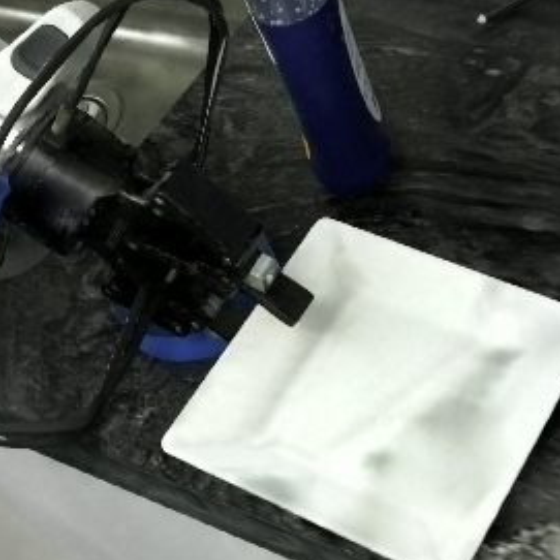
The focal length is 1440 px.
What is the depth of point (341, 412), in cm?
80.0
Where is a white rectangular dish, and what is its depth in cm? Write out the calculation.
Position in the image: (422, 443)
Opposite edges: (247, 320), (528, 454)
Span in pixels = √((528 - 247)² + (454 - 320)²) = 311 px
Real span ≈ 17.9 cm
Depth = focal length · real span / span in pixels = 1440 · 17.9 / 311 = 82.9 cm
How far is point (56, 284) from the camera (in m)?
0.98
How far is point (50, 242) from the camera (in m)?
0.79
